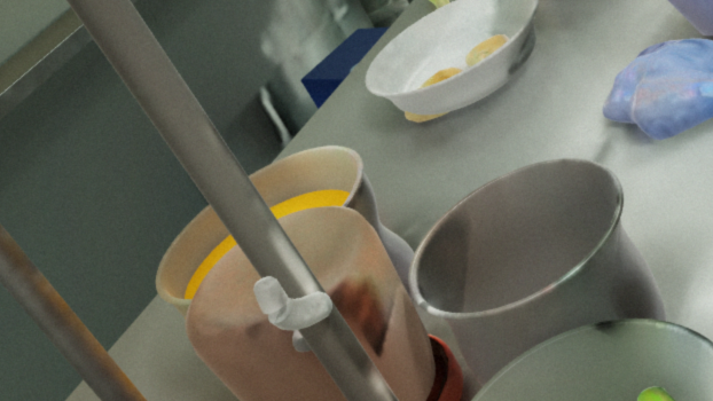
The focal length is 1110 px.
[INFO] estimated depth of the white dish at (440, 36) (centimeters): 130
[INFO] the blue cloth at (664, 100) ↔ the white dish at (440, 36) distance (centimeters): 43
[INFO] the blue cloth at (664, 100) range from camera (centimeters): 92
[INFO] which nearer the spot at (407, 260) or the spot at (534, 244): spot at (534, 244)
[INFO] more distant: the spot at (373, 123) or the spot at (530, 272): spot at (373, 123)
[INFO] depth of the spot at (393, 309) (centimeters): 75
[INFO] the spot at (659, 306) distance to camera (centimeters): 74
